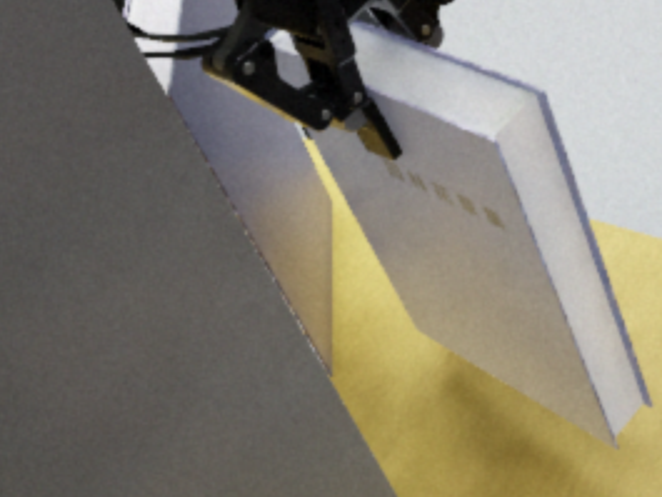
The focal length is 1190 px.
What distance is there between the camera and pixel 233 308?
30.2 cm

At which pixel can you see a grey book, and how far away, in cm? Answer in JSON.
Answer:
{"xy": [470, 280], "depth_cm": 62.6}

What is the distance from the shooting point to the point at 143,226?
0.27m

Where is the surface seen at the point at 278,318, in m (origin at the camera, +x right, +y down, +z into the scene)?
(-0.014, 0.019, 0.318)

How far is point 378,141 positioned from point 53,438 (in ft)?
1.05

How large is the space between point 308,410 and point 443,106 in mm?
215

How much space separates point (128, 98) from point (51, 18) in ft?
0.09

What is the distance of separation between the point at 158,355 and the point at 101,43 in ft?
0.26

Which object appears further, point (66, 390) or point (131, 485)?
point (131, 485)

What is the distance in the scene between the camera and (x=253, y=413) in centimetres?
32.1

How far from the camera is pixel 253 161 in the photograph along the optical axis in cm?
72.9

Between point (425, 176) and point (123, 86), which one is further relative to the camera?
point (425, 176)

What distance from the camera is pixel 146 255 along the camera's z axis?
0.894 ft

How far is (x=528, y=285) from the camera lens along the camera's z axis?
0.57 meters

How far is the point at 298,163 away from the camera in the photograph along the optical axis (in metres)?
0.83

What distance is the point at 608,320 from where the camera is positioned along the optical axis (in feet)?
1.99

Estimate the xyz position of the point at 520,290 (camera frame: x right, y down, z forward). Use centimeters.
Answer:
(9.4, 2.1, 58.4)
